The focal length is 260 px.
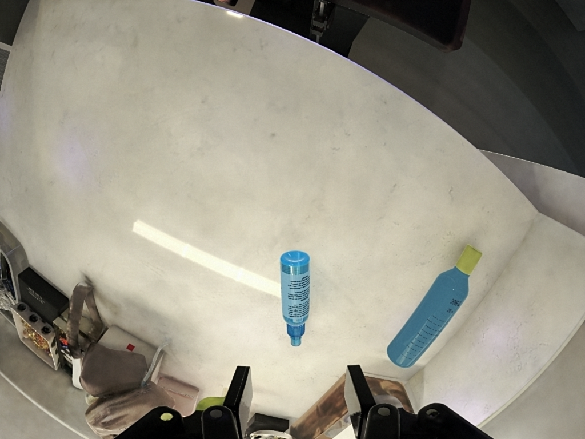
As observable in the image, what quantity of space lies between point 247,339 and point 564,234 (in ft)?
1.470

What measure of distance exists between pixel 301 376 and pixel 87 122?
450 millimetres

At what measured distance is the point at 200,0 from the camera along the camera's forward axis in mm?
302

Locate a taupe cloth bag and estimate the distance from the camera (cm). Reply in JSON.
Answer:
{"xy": [121, 380], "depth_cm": 23.5}

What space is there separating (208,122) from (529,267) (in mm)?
432

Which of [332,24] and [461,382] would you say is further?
[332,24]

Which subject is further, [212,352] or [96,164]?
[212,352]

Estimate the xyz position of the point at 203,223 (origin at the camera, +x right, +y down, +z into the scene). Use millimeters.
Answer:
(-95, 5, 269)

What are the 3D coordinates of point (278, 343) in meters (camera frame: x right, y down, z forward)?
(-0.019, 0.167, 0.328)

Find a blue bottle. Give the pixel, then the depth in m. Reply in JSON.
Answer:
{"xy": [293, 261], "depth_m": 0.254}

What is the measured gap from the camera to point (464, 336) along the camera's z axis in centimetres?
31.3

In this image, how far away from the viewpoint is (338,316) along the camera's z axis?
12.27 inches

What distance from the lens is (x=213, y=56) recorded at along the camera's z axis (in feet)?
0.692

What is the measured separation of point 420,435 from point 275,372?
1.087 ft

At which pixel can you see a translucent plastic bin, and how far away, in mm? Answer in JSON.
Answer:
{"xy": [11, 244], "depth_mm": 262}

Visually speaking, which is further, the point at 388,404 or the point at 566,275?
the point at 566,275

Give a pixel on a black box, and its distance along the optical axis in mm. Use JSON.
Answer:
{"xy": [39, 301], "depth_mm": 282}

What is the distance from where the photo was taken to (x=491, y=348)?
0.843 ft

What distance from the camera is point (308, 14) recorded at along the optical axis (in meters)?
0.831

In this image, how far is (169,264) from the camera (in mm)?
287

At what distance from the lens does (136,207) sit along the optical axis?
262mm
